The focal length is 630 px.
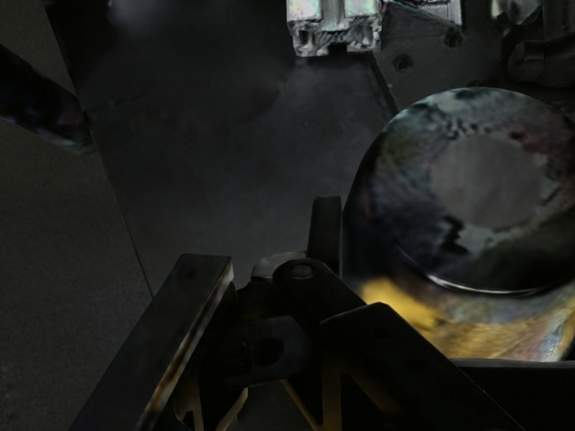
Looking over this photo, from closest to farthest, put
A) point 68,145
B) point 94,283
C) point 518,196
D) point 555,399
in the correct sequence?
point 555,399
point 518,196
point 68,145
point 94,283

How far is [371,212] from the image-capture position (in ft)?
0.466

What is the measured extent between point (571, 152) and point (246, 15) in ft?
0.697

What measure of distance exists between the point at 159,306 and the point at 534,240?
81 millimetres

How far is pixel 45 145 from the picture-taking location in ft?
4.027

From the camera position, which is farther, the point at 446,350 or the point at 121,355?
the point at 446,350

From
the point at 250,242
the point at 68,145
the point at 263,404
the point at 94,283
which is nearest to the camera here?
the point at 250,242

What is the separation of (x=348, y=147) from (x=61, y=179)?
1021 mm

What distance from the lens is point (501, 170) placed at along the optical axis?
14.3 cm

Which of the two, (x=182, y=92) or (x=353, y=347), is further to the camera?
(x=182, y=92)

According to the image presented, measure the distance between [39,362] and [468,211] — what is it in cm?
117.4

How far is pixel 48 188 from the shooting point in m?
1.214

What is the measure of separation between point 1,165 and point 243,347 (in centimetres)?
124.4

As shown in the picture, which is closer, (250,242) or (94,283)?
(250,242)

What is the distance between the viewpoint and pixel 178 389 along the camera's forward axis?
0.096 meters

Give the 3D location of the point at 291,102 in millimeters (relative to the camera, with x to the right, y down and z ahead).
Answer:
(2, -55, 309)

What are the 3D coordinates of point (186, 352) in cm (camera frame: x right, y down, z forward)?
(-1.6, 2.2, 10.0)

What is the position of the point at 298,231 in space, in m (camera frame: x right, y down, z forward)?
(0.005, 0.008, 0.301)

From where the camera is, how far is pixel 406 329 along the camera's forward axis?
0.318ft

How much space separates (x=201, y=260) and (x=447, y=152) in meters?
0.065

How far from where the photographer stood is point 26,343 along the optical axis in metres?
1.175

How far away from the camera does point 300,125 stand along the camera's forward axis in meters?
0.307

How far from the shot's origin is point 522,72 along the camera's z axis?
0.853 feet
